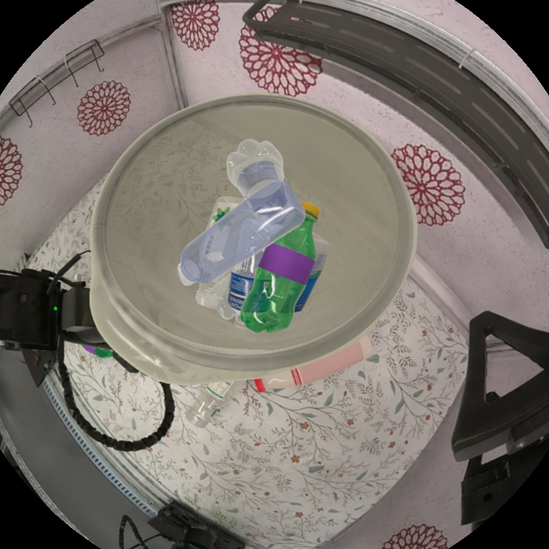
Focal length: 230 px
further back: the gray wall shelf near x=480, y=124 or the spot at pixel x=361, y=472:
The spot at pixel x=361, y=472
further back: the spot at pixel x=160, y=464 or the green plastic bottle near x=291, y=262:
The spot at pixel x=160, y=464
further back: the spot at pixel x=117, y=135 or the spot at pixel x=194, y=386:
The spot at pixel x=117, y=135
